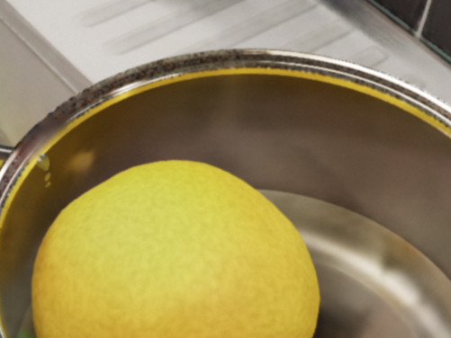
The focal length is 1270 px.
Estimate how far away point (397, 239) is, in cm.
33.6
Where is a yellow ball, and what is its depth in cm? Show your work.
Pixel: (195, 271)
Opposite edges: (32, 318), (312, 263)
Span in the image = sqrt((312 - 32)^2 + (318 - 263)^2) = 285 px
Physical span: about 6.6 cm
Depth = focal length * physical span / span in the image = 1270 * 6.6 / 285 = 29.4 cm
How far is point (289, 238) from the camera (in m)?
0.296
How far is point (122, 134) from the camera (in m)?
0.320
